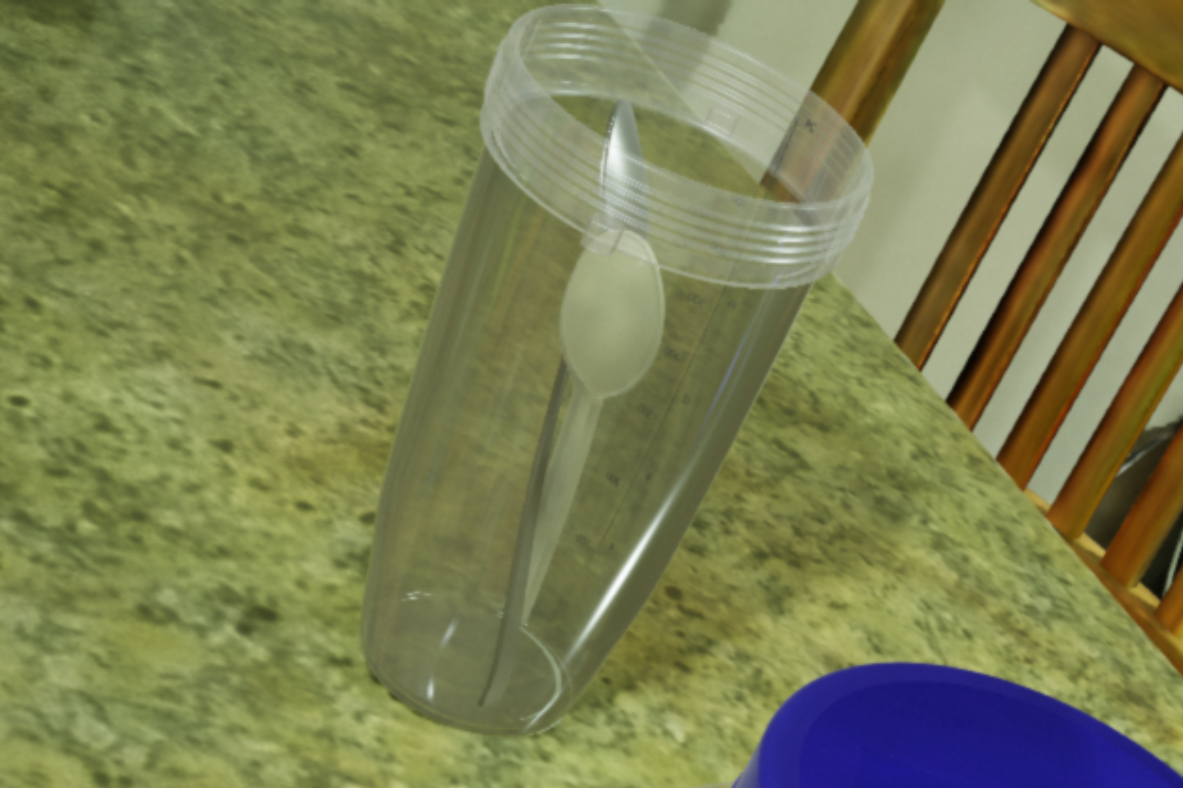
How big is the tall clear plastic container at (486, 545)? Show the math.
Actual span ≈ 20.1 cm
Edges: (522, 735), (705, 34)
Apparent span = sqrt((705 - 522)^2 + (735 - 34)^2) = 724 px
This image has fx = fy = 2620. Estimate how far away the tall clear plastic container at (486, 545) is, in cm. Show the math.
Depth = focal length * actual span / apparent span = 2620 * 20.1 / 724 = 72.7 cm
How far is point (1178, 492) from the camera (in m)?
1.47
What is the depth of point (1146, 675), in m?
0.93
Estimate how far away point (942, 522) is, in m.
0.96
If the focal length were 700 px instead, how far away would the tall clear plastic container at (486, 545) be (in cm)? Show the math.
Depth = focal length * actual span / apparent span = 700 * 20.1 / 724 = 19.4 cm
